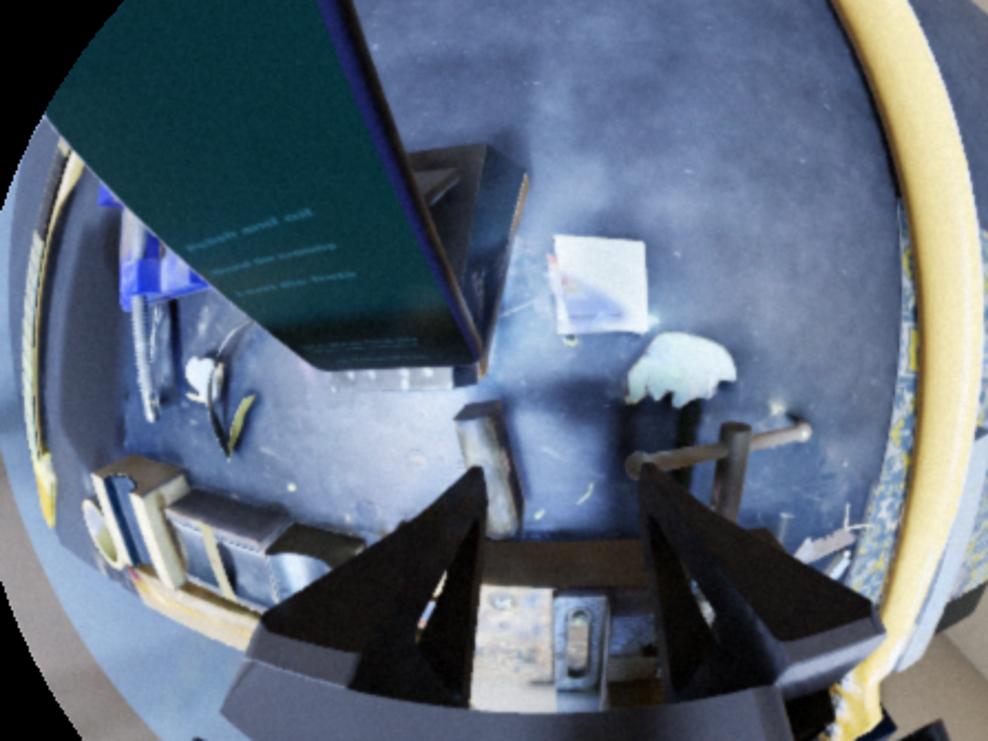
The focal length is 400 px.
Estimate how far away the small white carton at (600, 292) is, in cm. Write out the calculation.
True size: about 4.1 cm
Endpoints: (600, 239), (600, 327)
Size in pixels = 327 - 239 = 88 px
Distance = focal length * true size / size in pixels = 400 * 4.1 / 88 = 18.6 cm
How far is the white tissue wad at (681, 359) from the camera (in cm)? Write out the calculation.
True size: about 3.8 cm
Endpoints: (677, 406), (684, 331)
Size in pixels = sqrt((684 - 677)^2 + (406 - 331)^2) = 75 px
Distance = focal length * true size / size in pixels = 400 * 3.8 / 75 = 20.3 cm
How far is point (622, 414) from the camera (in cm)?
21.3
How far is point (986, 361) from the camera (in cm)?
19.8
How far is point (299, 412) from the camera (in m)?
0.214
